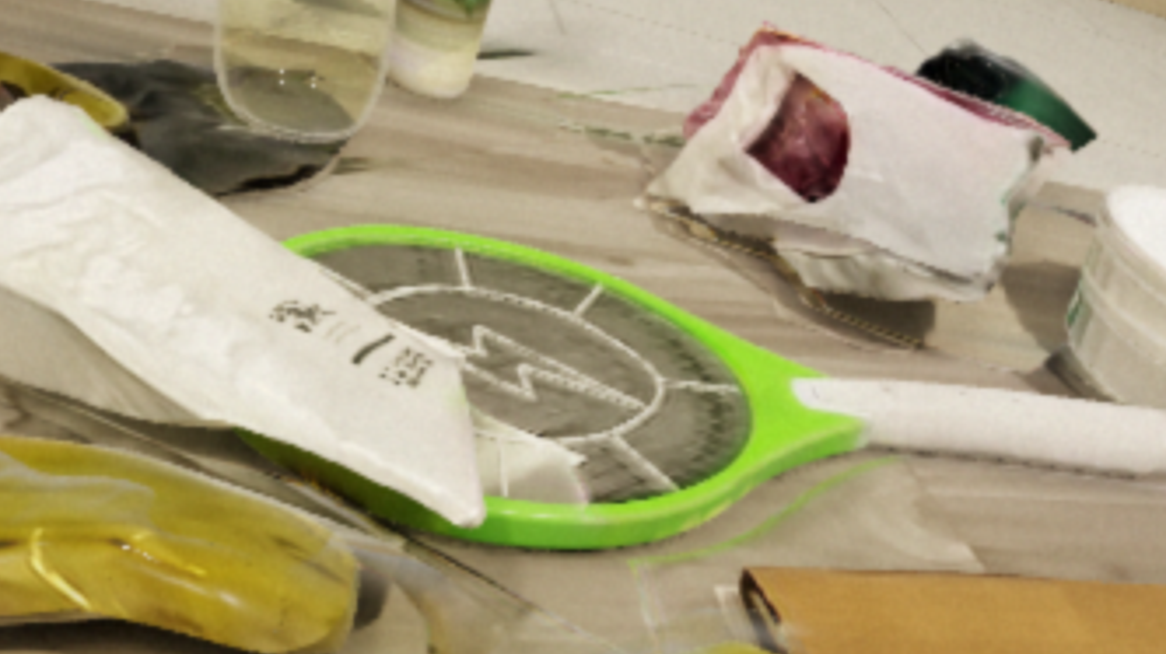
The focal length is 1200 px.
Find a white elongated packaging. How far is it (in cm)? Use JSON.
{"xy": [15, 204], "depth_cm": 39.7}
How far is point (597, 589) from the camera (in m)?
0.45
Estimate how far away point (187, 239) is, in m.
0.40
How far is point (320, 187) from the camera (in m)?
0.60
